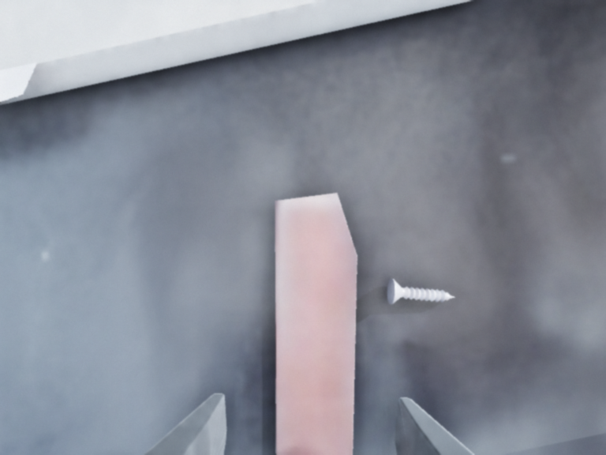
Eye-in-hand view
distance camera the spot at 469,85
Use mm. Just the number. 127
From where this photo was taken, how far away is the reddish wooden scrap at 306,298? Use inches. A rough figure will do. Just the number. 5
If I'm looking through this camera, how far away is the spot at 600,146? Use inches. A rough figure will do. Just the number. 5
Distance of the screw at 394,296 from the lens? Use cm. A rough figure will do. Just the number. 12
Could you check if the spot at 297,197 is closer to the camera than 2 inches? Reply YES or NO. NO.
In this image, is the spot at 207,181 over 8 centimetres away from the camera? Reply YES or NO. YES.
